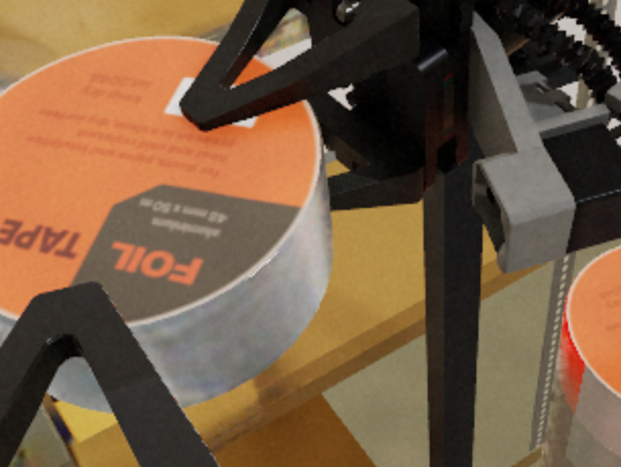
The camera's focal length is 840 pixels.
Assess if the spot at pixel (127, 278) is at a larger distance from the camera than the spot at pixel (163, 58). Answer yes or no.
No

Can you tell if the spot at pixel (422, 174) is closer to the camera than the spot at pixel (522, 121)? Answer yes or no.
No

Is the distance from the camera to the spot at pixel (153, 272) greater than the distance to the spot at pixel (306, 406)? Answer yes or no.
No

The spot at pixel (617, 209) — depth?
26.4 cm

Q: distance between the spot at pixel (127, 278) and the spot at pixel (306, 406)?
87.3 cm

